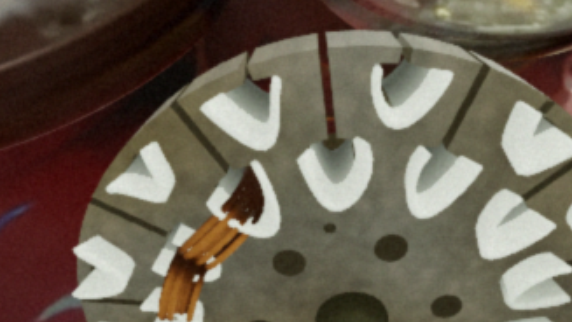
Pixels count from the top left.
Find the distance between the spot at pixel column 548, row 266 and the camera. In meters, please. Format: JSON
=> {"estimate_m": 0.094}
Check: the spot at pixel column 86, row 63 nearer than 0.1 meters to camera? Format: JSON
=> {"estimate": false}
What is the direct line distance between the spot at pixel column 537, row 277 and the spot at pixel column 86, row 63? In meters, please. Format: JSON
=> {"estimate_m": 0.163}
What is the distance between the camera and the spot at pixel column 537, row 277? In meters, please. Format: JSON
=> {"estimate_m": 0.093}
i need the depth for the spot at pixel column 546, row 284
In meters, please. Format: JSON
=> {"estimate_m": 0.101}
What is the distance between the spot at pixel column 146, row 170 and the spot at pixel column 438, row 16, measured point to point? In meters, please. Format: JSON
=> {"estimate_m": 0.155}
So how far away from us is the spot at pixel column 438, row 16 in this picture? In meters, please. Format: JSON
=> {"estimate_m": 0.197}
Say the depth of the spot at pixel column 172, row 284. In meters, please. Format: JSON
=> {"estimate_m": 0.099}
